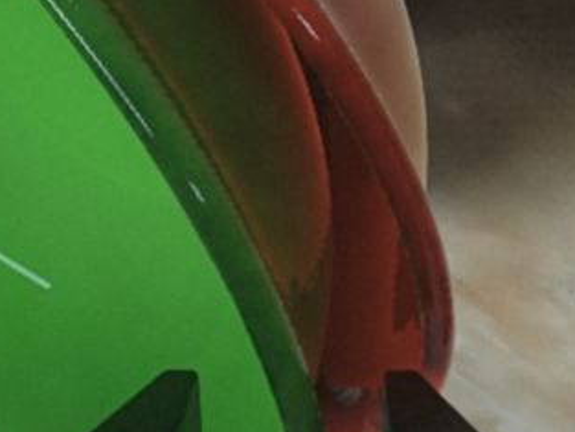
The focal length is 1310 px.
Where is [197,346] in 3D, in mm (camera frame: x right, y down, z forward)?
(-15, 22, 221)

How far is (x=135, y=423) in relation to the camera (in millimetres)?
136

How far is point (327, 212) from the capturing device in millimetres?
159

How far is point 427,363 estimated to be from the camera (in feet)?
0.529

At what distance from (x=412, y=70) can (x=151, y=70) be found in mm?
53

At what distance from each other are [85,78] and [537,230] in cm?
8.5

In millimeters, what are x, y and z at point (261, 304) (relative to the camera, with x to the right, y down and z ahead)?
(-2, 8, 123)

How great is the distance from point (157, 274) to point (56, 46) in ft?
0.143

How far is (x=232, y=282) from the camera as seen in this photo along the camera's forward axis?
0.121 metres

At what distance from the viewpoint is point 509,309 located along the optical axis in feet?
0.859

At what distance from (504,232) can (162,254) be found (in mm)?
63

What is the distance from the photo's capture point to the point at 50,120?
234mm

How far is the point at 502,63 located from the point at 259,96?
0.076m

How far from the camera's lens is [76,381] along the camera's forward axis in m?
0.237

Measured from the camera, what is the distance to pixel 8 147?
24.5cm

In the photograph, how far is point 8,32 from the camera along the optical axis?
0.223m

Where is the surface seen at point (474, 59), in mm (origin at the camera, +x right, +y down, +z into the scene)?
(30, -25, 208)
